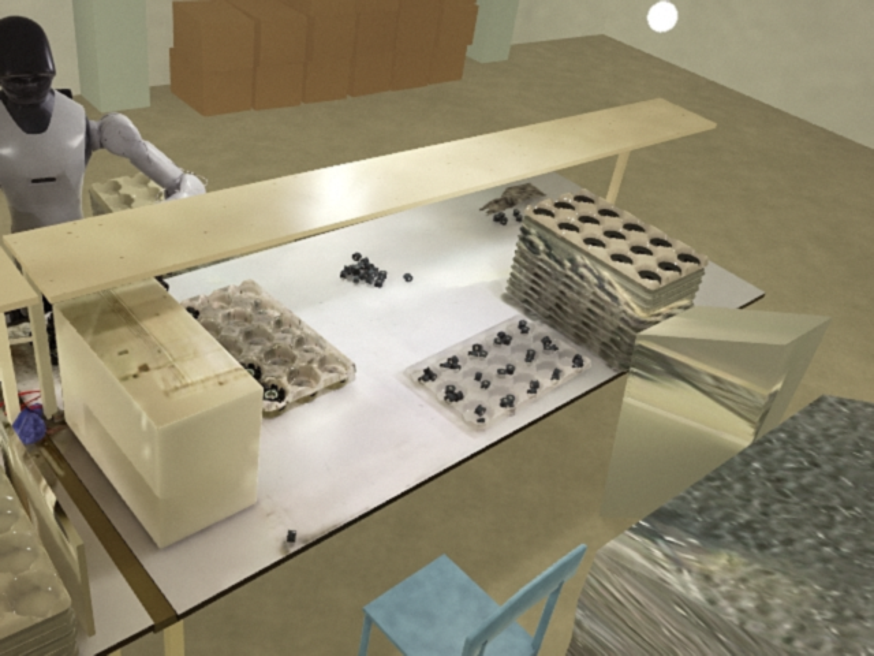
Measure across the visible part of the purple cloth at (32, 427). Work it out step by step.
True size ≈ 9.9 cm
Edges: (23, 408), (39, 440)
Apparent size = √((39 − 23)² + (440 − 408)²) = 36 px
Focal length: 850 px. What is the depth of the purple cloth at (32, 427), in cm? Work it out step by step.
Depth = focal length × true size / apparent size = 850 × 9.9 / 36 = 233.8 cm
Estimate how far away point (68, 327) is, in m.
2.099
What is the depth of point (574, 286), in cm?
302.4
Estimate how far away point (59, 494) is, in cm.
217.7
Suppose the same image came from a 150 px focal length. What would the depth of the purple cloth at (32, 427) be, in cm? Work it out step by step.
Depth = focal length × true size / apparent size = 150 × 9.9 / 36 = 41.2 cm
